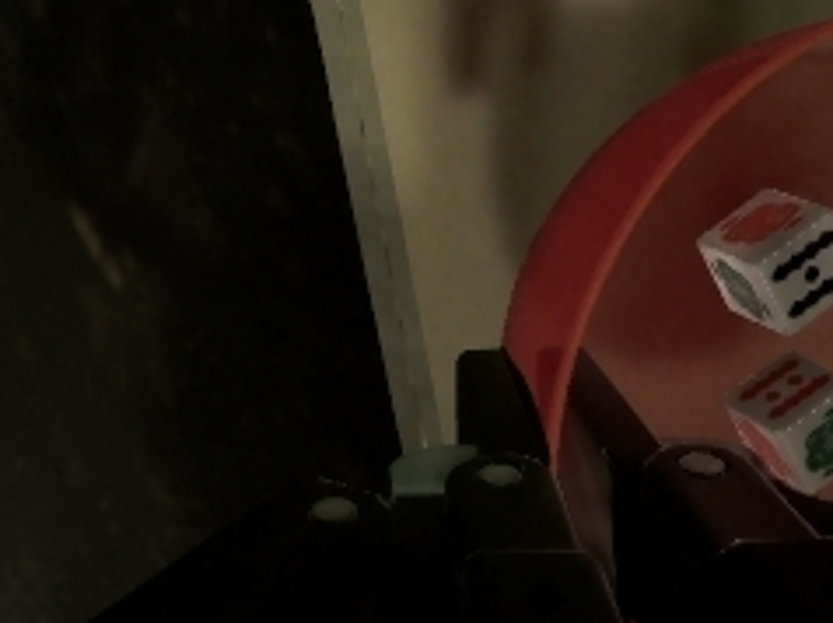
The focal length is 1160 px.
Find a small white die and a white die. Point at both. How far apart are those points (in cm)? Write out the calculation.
Small white die: pixel (806, 432), depth ≈ 19.4 cm
White die: pixel (761, 260), depth ≈ 18.2 cm
Gap across the image ≈ 3.1 cm
Depth gap = 19.4 - 18.2 = 1.2 cm
Distance = sqrt(gap across the image^2 + depth gap^2) = sqrt(3.1^2 + 1.2^2) = 3.3 cm
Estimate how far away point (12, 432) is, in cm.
29.5
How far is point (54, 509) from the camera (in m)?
0.305
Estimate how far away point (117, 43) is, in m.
0.272
